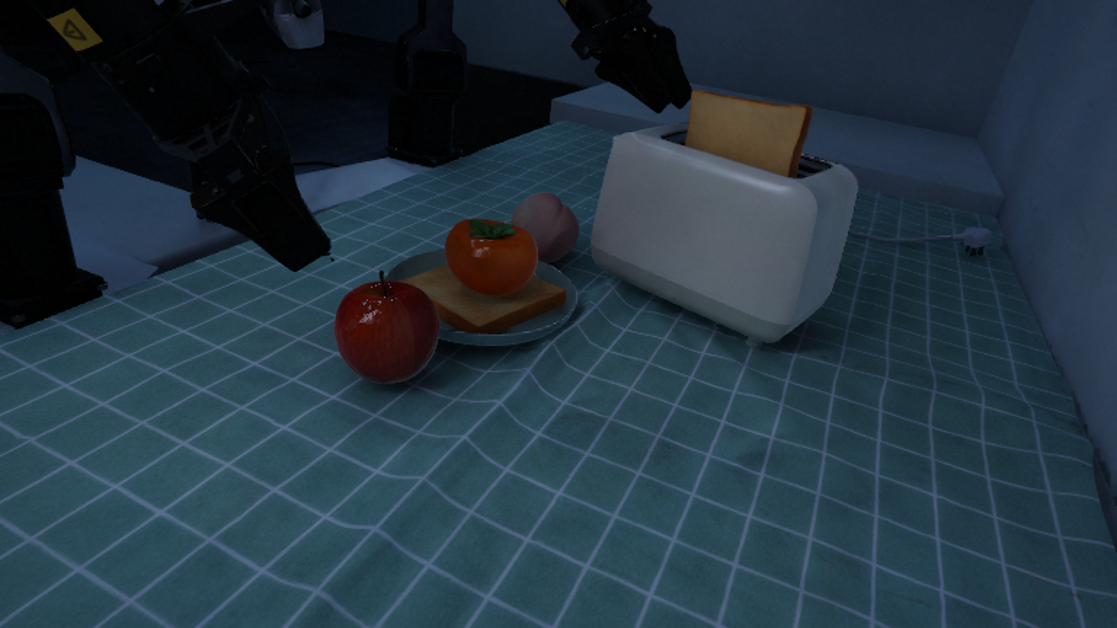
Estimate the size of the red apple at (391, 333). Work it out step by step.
Real size ≈ 7.7 cm
Edge pixels: (338, 307), (433, 354)
Size in pixels = sqrt((433 - 338)^2 + (354 - 307)^2) = 106 px
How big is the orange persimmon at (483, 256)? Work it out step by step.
Real size ≈ 8.2 cm
Edge pixels: (445, 246), (534, 269)
Size in pixels = sqrt((534 - 445)^2 + (269 - 246)^2) = 92 px
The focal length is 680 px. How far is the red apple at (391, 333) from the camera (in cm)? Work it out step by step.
Distance from the camera = focal length * real size / size in pixels = 680 * 7.7 / 106 = 49.4 cm
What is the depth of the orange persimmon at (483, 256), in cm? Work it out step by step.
Distance from the camera = focal length * real size / size in pixels = 680 * 8.2 / 92 = 60.6 cm
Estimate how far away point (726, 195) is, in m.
0.601
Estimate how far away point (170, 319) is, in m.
0.572
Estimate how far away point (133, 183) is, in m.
1.039
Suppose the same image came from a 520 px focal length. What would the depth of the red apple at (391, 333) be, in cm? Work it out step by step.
Distance from the camera = focal length * real size / size in pixels = 520 * 7.7 / 106 = 37.8 cm
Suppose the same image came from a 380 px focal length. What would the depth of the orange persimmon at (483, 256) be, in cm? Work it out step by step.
Distance from the camera = focal length * real size / size in pixels = 380 * 8.2 / 92 = 33.9 cm
